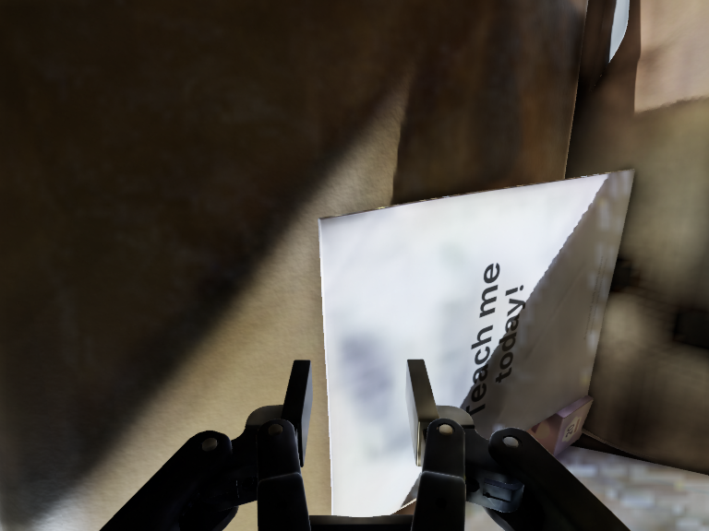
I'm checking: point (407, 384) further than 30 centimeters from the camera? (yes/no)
no
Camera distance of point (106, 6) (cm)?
Around 16.9 centimeters.
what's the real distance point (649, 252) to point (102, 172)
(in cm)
Close to 41.2 centimeters.
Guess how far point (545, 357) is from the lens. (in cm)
Maybe 36.7 centimeters.
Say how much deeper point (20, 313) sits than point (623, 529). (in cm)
Roughly 9.0 centimeters.
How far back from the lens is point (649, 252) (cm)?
That's 35.8 centimeters.
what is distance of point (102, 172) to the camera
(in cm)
Close to 18.0 centimeters.
